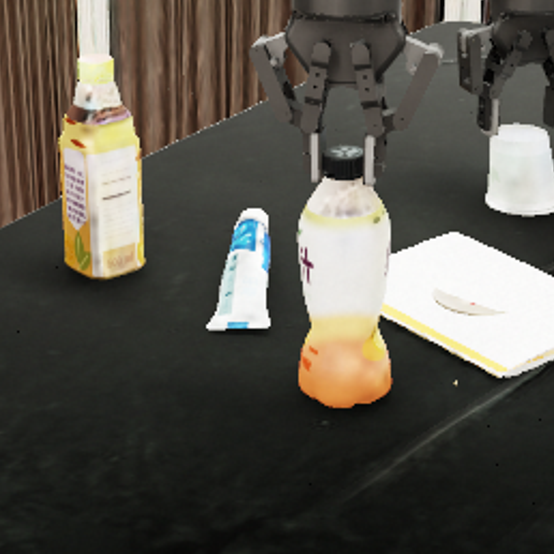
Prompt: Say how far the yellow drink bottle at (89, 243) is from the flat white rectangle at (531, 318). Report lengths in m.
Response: around 0.38 m

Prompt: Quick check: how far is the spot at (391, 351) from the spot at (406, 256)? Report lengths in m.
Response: around 0.15 m

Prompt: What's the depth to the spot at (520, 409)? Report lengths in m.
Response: around 1.21 m

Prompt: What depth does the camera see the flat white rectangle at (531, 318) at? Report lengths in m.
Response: around 1.32 m

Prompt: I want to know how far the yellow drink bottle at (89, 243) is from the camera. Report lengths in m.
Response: around 1.40 m

